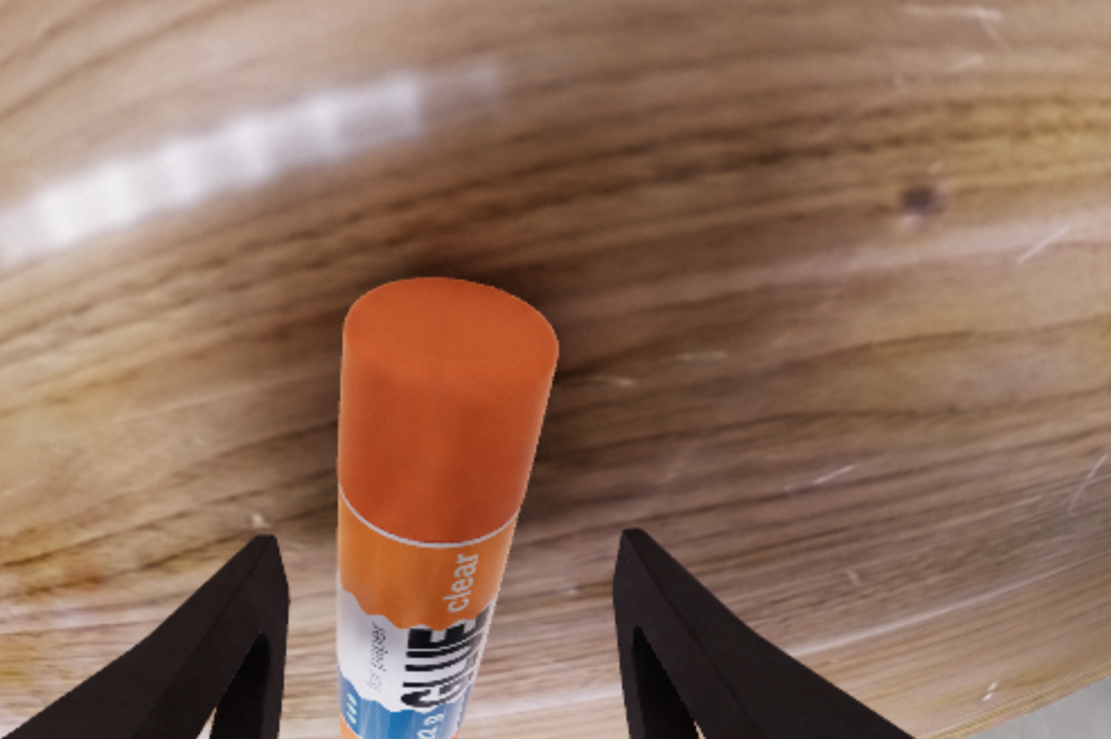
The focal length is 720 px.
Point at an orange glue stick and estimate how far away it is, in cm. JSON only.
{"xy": [429, 672], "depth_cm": 11.2}
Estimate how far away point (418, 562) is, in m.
0.096
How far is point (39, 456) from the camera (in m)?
0.117
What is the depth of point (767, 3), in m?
0.077
